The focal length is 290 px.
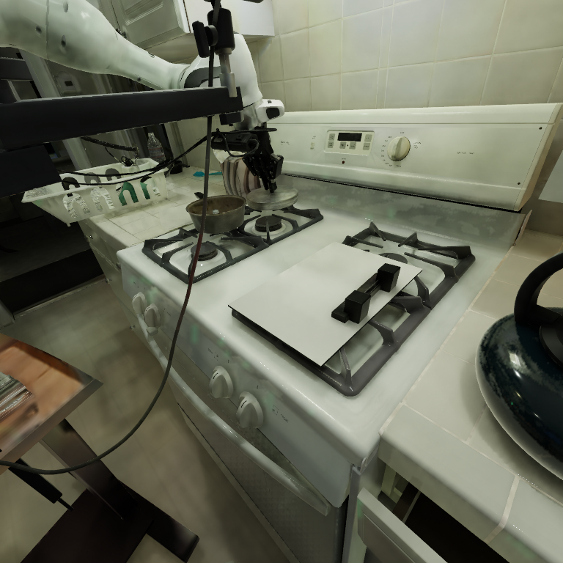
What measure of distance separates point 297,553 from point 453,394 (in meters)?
0.621

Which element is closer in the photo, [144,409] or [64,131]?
[64,131]

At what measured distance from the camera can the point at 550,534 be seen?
24.0 cm

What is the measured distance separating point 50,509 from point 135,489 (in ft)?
1.036

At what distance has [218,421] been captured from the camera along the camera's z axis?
1.672ft

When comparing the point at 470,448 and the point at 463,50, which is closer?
the point at 470,448

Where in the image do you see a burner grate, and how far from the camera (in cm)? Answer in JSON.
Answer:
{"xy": [408, 326], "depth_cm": 44.9}

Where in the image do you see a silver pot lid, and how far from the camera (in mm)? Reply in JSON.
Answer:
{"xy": [270, 197], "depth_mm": 809}

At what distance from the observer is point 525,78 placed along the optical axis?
0.551 m

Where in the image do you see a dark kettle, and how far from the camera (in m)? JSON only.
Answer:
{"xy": [535, 402], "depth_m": 0.258}

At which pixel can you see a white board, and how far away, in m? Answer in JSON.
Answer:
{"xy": [311, 304], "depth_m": 0.471}

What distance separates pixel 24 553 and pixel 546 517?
1.533 m

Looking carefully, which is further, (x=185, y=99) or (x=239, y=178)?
(x=239, y=178)

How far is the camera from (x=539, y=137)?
19.55 inches

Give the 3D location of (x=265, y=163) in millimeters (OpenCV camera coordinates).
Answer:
(-42, -313, 767)

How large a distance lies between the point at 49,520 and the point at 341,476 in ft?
4.452

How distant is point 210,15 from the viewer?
0.921ft

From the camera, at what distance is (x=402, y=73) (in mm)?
689

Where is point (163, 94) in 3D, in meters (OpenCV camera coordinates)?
(-0.104, -0.163, 0.254)

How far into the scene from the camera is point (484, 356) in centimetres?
31.5

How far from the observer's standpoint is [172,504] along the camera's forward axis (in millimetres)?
1078
